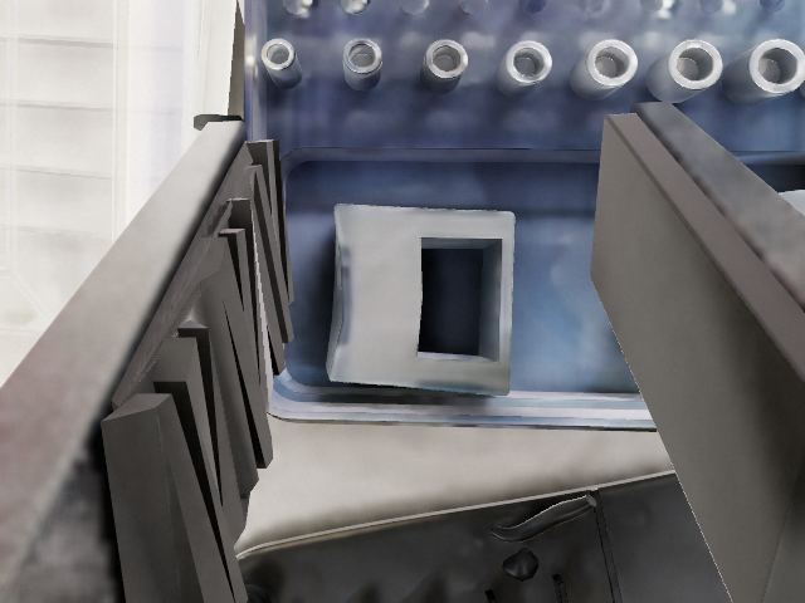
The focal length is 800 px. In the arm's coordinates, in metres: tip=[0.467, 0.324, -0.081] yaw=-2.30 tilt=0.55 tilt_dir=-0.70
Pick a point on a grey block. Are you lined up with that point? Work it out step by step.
Grey block: pixel (379, 250)
Going straight down, the gripper lands at: (437, 225)
Error right in the image ~ -0.008 m
Error up in the image ~ -0.003 m
Image right, in the arm's axes = (cos(yaw), sin(yaw)) = (cos(-2.30), sin(-2.30)) = (-0.666, -0.746)
Image up, in the arm's axes = (-sin(yaw), cos(yaw)) = (0.746, -0.666)
Move = error right * image right + error up * image up = -0.008 * (-0.666, -0.746) + (-0.003) * (0.746, -0.666) = (0.003, 0.008) m
Goal = tip + move = (0.467, 0.324) + (0.003, 0.008) = (0.470, 0.332) m
Distance to move = sqrt(0.003**2 + 0.008**2) = 0.009 m
Lined up (within 0.02 m)? 0.009 < 0.02, so yes
